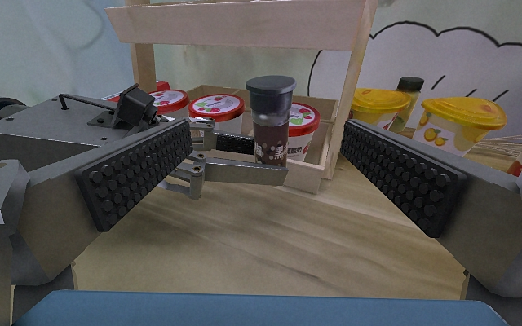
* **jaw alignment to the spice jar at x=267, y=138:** 0.2 centimeters right and 1.6 centimeters down.
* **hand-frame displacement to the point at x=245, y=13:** 2.8 centimeters left, 11.2 centimeters up and 16.7 centimeters forward.
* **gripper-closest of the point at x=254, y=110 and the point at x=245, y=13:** The point at x=254, y=110.
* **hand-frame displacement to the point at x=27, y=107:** 20.1 centimeters left, 1.1 centimeters up and 2.9 centimeters forward.
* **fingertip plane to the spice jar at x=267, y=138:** 3.9 centimeters.
